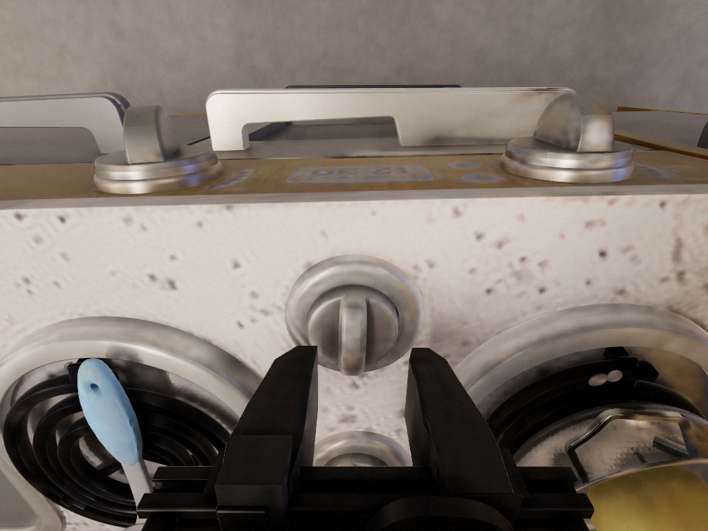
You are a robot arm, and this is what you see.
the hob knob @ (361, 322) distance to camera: 12.1 cm
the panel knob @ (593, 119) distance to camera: 14.3 cm
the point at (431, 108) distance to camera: 23.0 cm
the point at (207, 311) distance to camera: 14.2 cm
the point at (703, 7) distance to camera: 59.1 cm
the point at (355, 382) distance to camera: 15.9 cm
